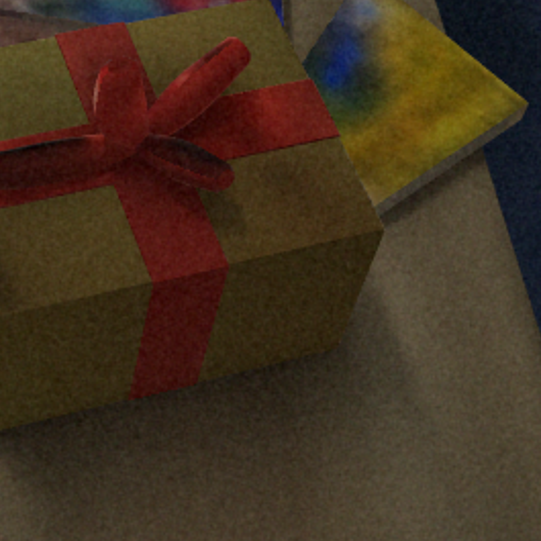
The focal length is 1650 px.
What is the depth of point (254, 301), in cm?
83.3
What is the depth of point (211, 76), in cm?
83.2
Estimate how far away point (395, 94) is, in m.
0.999
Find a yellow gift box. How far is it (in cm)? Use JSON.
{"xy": [113, 258], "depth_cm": 79.6}
